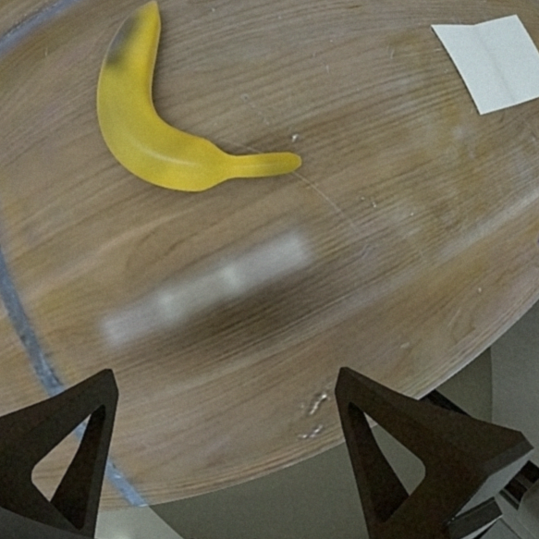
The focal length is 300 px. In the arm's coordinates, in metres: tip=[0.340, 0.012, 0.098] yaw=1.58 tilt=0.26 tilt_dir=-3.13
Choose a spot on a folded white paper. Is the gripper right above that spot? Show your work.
Folded white paper: pixel (498, 67)
Where the gripper would land: (226, 322)
Error right in the picture ≈ 0.287 m
Error up in the picture ≈ 0.250 m
Picture right, in the arm's axes = (cos(yaw), sin(yaw)) = (cos(1.58), sin(1.58)) = (-0.009, 1.000)
Picture up, in the arm's axes = (-sin(yaw), cos(yaw)) = (-1.000, -0.009)
Move = error right × picture right + error up × picture up = 0.287 × (-0.009, 1.000) + 0.250 × (-1.000, -0.009) = (-0.253, 0.285) m
New position = tip + move = (0.340, 0.012) + (-0.253, 0.285) = (0.087, 0.297) m
Length of the move = √((-0.253)² + 0.285²) = 0.381 m
Lined up (within 0.02 m)? 0.381 ≥ 0.02, so no
